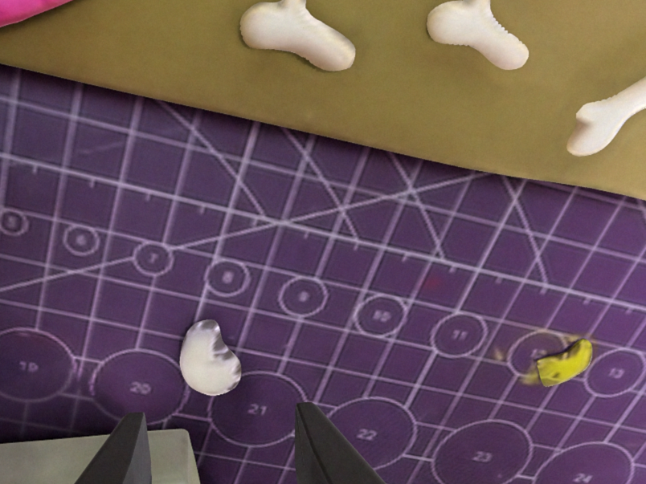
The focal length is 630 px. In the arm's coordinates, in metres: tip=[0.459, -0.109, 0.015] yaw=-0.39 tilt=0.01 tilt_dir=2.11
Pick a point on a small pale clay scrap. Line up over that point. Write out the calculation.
Small pale clay scrap: pixel (200, 346)
Where the gripper would land: (218, 355)
Gap right in the image ≈ -0.003 m
Gap up in the image ≈ 0.003 m
Image right, in the arm's axes = (cos(yaw), sin(yaw)) = (cos(-0.39), sin(-0.39)) = (0.925, -0.380)
Image up, in the arm's axes = (-sin(yaw), cos(yaw)) = (0.380, 0.925)
Move = gap right × image right + gap up × image up = -0.003 × (0.925, -0.380) + 0.003 × (0.380, 0.925) = (-0.002, 0.004) m
New position = tip + move = (0.459, -0.109) + (-0.002, 0.004) = (0.457, -0.105) m
Distance to move = √((-0.002)² + 0.004²) = 0.004 m
Already lined up (within 0.02 m)? 0.004 < 0.02, so yes
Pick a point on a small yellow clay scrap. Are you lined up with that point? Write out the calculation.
Small yellow clay scrap: pixel (573, 364)
Where the gripper would land: (218, 355)
Gap right in the image ≈ 0.075 m
Gap up in the image ≈ -0.009 m
Image right, in the arm's axes = (cos(yaw), sin(yaw)) = (cos(-0.39), sin(-0.39)) = (0.925, -0.380)
Image up, in the arm's axes = (-sin(yaw), cos(yaw)) = (0.380, 0.925)
Move = gap right × image right + gap up × image up = 0.075 × (0.925, -0.380) + (-0.009) × (0.380, 0.925) = (0.066, -0.037) m
New position = tip + move = (0.459, -0.109) + (0.066, -0.037) = (0.525, -0.146) m
Distance to move = √(0.066² + (-0.037)²) = 0.076 m
Lined up (within 0.02 m)? 0.076 ≥ 0.02, so no
